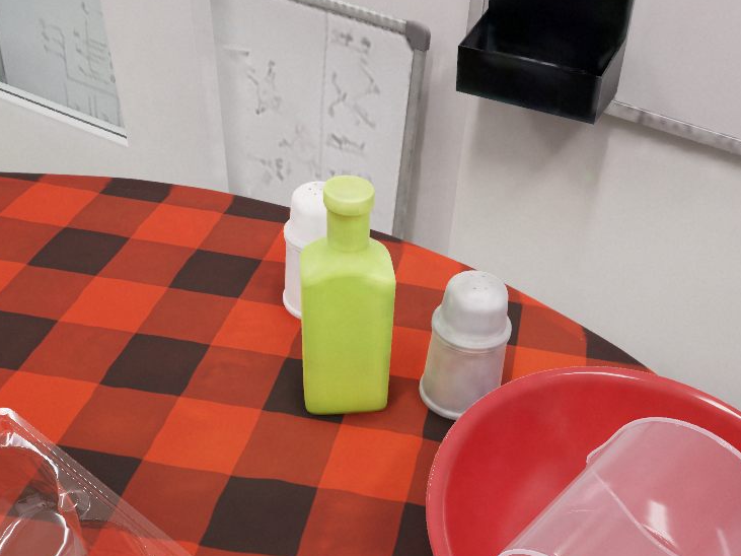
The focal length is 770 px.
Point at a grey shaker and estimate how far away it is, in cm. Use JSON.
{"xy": [478, 316], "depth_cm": 35.1}
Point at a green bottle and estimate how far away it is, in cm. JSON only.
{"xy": [337, 318], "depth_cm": 33.9}
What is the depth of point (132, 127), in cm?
129.5
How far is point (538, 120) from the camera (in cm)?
118.6
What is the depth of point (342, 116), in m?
1.26
